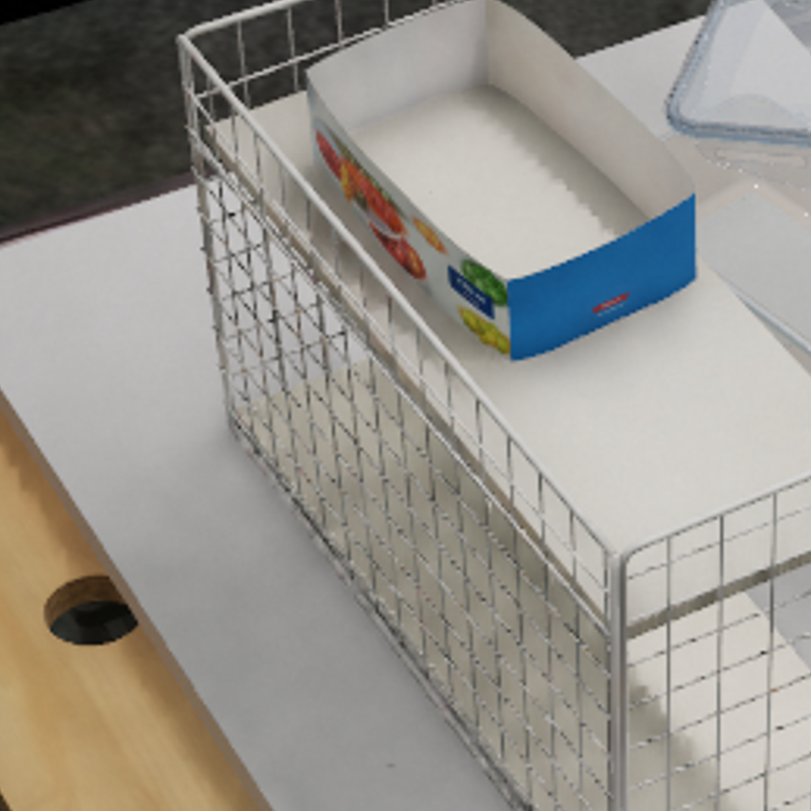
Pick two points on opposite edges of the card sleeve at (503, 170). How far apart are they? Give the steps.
True size ≈ 12.8 cm
Edges: (404, 270), (596, 78)
Size in the image = √((596 − 404)² + (270 − 78)²) = 272 px
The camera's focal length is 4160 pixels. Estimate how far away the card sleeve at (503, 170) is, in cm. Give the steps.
Distance from the camera = focal length × true size / size in the image = 4160 × 12.8 / 272 = 195.8 cm
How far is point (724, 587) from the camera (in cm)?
175.1
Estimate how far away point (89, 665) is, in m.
2.00
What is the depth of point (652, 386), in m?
1.83
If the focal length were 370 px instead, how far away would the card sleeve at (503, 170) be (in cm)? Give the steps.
Distance from the camera = focal length × true size / size in the image = 370 × 12.8 / 272 = 17.4 cm
